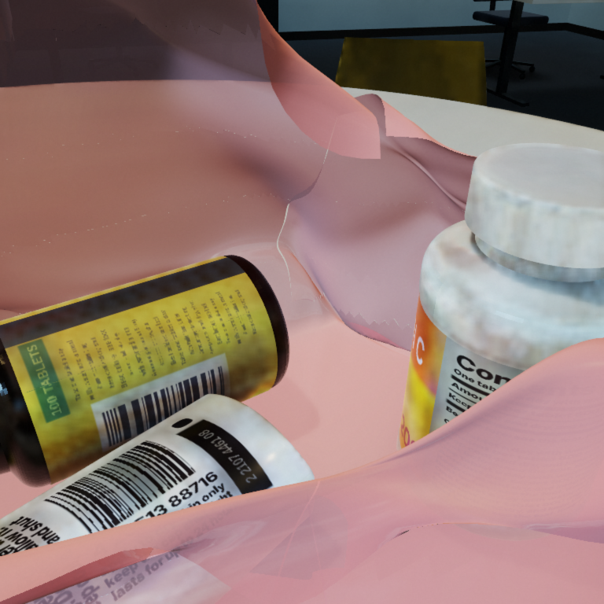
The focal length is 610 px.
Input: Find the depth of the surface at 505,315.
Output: 127 millimetres.
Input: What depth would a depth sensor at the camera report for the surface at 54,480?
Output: 163 millimetres.
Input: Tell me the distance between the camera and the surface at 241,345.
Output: 178 millimetres.
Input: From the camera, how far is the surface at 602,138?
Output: 459 millimetres.
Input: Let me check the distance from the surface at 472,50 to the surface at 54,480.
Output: 1552 millimetres.
